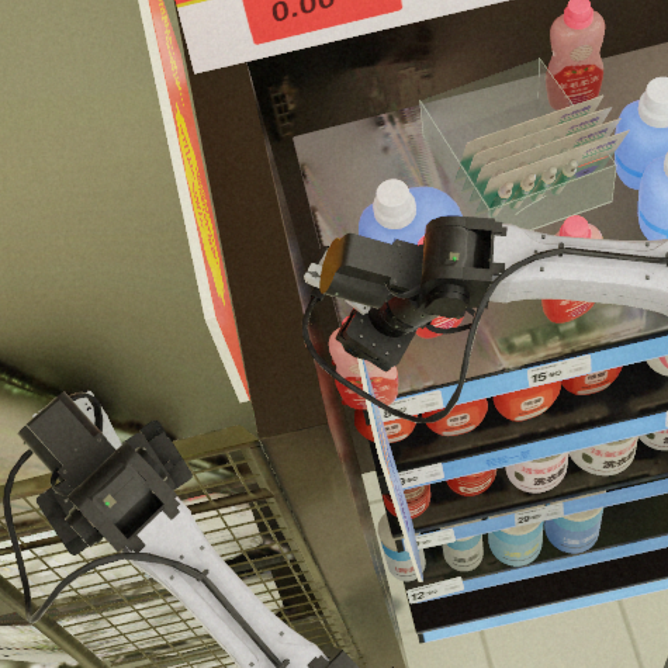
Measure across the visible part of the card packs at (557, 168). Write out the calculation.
True size ≈ 18.0 cm
Edges: (482, 195), (617, 148)
Size in pixels = √((617 − 482)² + (195 − 148)²) = 143 px
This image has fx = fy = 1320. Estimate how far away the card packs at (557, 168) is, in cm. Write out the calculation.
Distance from the camera = focal length × true size ÷ size in pixels = 1320 × 18.0 ÷ 143 = 166.2 cm
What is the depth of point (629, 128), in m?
1.648
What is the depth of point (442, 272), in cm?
121.5
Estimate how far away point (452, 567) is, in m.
2.422
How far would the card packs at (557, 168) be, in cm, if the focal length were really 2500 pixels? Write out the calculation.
Distance from the camera = focal length × true size ÷ size in pixels = 2500 × 18.0 ÷ 143 = 314.7 cm
